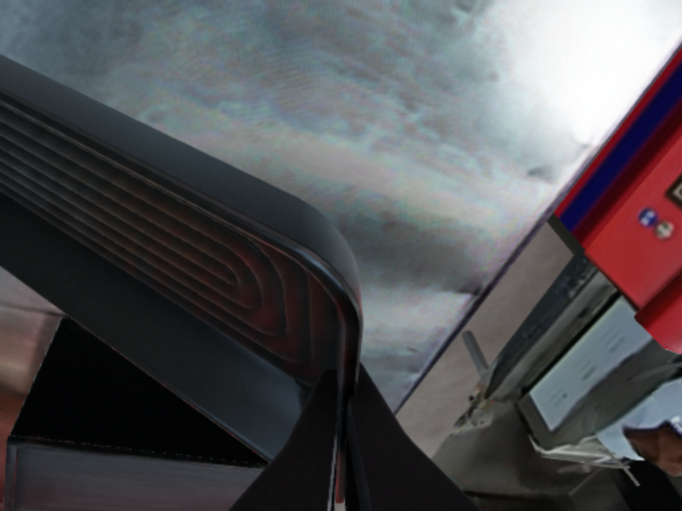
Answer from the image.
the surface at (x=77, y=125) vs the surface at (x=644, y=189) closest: the surface at (x=77, y=125)
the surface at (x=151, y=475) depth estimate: 30cm
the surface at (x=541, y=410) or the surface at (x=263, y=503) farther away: the surface at (x=541, y=410)
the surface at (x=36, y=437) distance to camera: 27cm
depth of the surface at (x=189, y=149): 10cm
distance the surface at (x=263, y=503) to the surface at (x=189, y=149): 7cm
